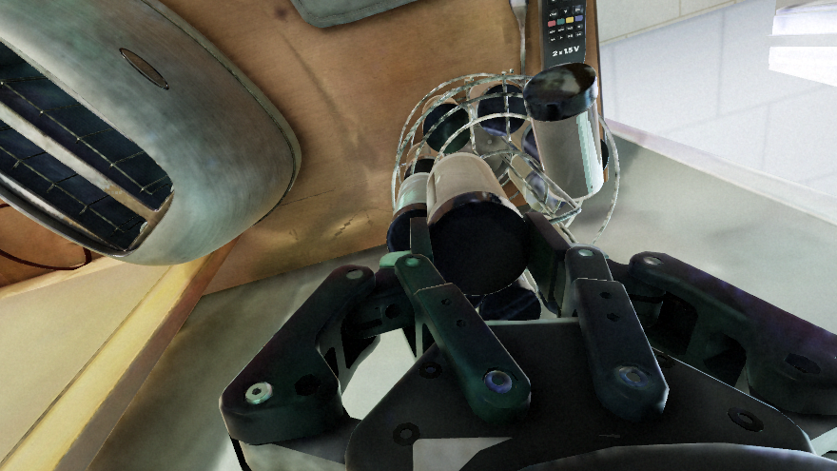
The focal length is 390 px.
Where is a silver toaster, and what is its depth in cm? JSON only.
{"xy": [53, 100], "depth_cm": 30.3}
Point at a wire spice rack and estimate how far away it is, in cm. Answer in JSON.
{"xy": [480, 143], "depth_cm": 45.5}
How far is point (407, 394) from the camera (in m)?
0.079
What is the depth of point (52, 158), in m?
0.330
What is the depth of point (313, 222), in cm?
50.5
